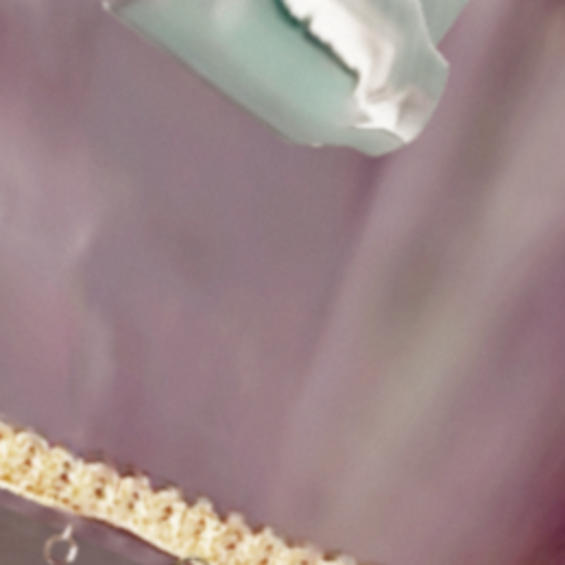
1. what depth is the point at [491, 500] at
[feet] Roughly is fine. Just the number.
5
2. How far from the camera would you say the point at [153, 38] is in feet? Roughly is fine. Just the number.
4
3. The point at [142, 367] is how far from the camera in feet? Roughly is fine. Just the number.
4
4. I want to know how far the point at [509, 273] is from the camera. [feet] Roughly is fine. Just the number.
5
